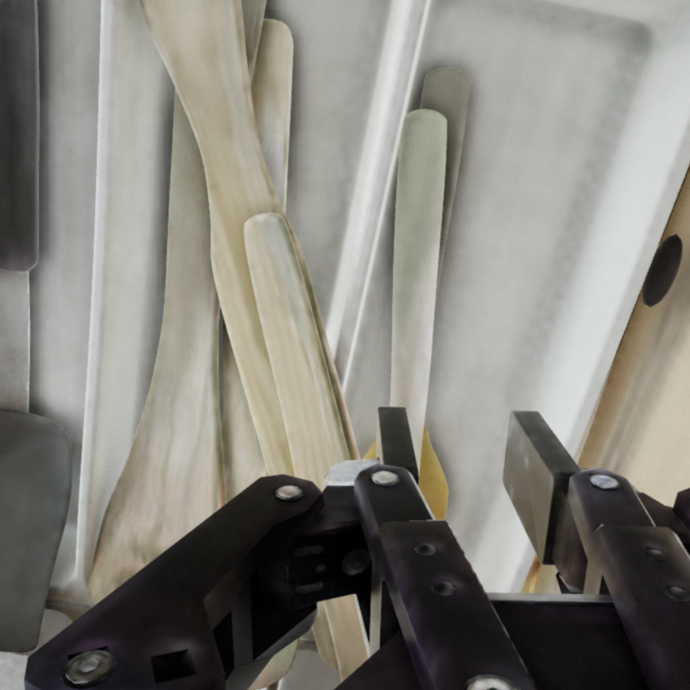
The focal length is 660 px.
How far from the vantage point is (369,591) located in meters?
0.125

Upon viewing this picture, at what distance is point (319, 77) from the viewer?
0.820ft

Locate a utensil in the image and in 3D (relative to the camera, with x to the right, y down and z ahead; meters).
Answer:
(423, 131), at (0.029, -0.079, 0.245)

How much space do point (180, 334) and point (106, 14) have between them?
0.113 m

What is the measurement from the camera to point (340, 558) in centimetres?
11.9

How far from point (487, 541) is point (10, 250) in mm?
244

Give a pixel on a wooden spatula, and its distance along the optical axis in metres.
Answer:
(308,449), 0.247 metres

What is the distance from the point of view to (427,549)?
0.095m

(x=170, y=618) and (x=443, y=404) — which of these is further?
(x=443, y=404)

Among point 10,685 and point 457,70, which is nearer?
point 10,685

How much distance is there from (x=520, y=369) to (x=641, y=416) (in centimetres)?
5.3

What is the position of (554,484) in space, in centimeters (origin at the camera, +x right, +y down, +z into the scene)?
(4.2, 2.8, 13.2)

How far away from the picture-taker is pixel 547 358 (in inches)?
11.06

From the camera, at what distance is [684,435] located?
0.235 m

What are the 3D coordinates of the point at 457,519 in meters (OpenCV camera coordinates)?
(0.056, 0.086, 0.324)

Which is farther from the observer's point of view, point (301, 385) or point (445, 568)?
point (301, 385)

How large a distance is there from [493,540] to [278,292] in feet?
0.535

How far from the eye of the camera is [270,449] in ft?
0.839

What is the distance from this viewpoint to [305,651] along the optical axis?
1.177 ft
